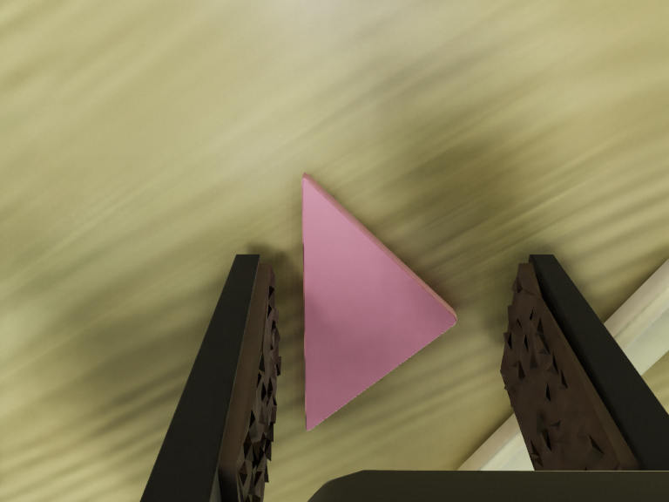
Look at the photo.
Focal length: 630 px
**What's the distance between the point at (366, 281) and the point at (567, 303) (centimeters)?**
4 centimeters

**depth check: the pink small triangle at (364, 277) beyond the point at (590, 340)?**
yep

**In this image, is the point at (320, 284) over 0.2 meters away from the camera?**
nope

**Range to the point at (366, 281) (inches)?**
5 inches

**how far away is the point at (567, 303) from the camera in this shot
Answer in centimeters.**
10 centimeters

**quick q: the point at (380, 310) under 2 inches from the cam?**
nope

